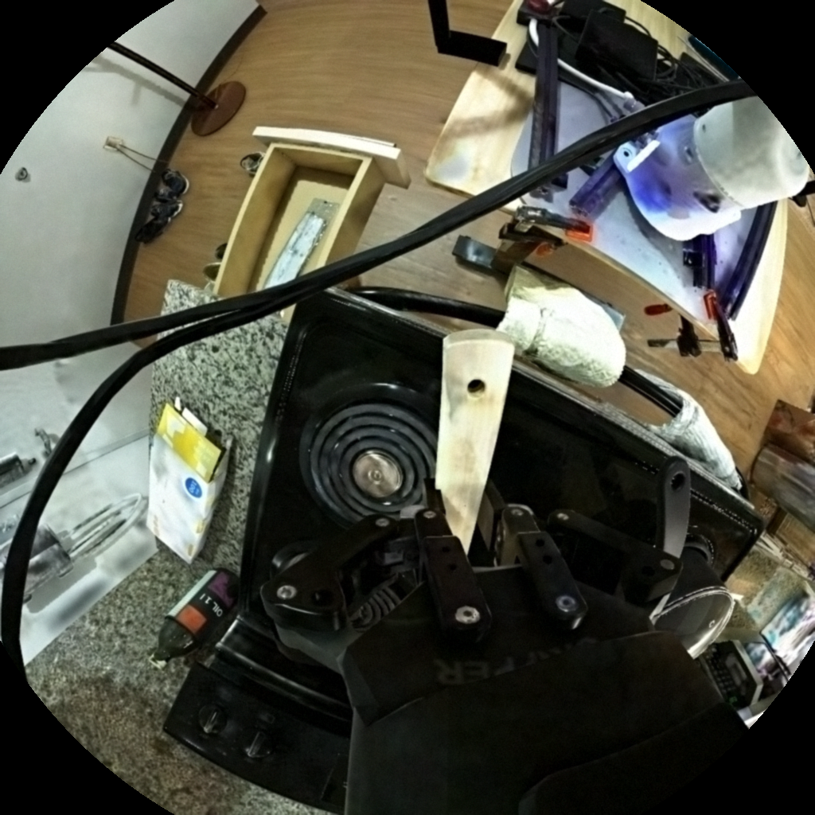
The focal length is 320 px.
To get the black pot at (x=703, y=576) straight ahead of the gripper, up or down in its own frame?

It's down.

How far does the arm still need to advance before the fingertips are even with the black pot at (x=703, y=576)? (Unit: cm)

It's 2.4 cm.

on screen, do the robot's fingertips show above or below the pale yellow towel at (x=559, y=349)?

The robot's fingertips appear below the pale yellow towel at (x=559, y=349) in the image.

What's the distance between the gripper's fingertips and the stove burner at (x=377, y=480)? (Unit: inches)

6.9 in.

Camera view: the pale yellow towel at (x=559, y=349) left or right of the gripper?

Right for the pale yellow towel at (x=559, y=349).

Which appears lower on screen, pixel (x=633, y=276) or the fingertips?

In the photo, the fingertips appear lower than pixel (x=633, y=276).

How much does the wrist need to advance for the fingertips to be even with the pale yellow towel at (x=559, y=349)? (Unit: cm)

Estimated 18.0 cm.

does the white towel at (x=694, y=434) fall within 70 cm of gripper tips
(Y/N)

Y

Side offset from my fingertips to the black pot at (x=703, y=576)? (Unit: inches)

Best guess: 12.3 in to the right.

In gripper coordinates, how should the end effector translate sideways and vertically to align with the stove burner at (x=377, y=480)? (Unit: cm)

To center the stove burner at (x=377, y=480) on the tool axis, the gripper moves 5.5 cm to the left and 5.8 cm down.

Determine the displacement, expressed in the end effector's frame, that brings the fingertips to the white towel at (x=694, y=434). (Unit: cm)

It's 36.6 cm to the right, 1.7 cm down and 14.7 cm forward in the gripper's frame.

